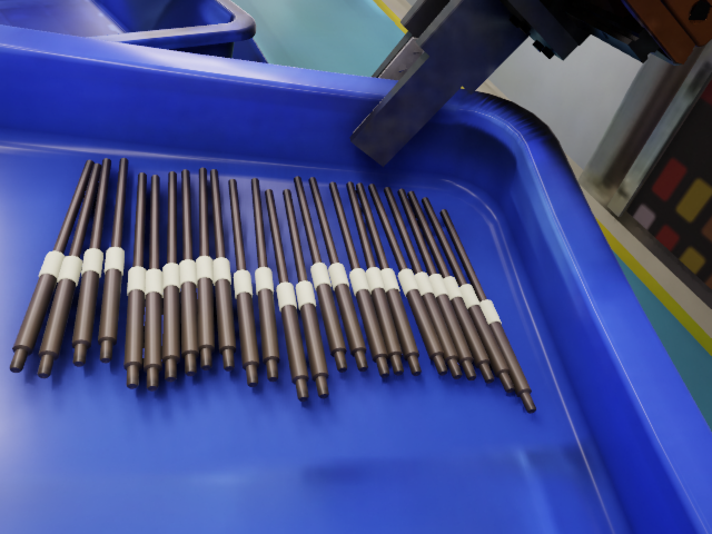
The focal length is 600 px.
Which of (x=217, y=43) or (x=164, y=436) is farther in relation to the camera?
(x=217, y=43)

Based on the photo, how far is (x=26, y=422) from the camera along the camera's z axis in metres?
0.145

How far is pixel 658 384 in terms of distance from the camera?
0.138 metres

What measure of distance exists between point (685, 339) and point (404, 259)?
164.9 centimetres

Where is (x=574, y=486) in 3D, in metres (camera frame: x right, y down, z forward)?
(0.057, 0.057, 0.157)

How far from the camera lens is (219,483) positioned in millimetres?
143

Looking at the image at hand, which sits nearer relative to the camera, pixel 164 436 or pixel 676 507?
pixel 676 507

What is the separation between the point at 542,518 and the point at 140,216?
0.481ft

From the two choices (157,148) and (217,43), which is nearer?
(157,148)

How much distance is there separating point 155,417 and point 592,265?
12.3 centimetres

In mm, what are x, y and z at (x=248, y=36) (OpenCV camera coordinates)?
(-78, -167, 435)

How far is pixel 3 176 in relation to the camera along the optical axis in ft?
0.667

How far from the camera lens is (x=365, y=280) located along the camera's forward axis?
19.1 cm

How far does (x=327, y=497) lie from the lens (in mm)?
145

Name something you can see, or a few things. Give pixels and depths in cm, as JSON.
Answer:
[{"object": "pin", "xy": [31, 329], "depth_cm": 15.4}]

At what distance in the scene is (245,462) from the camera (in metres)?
0.147

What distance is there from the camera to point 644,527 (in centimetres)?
13.8

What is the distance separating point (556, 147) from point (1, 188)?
189 mm
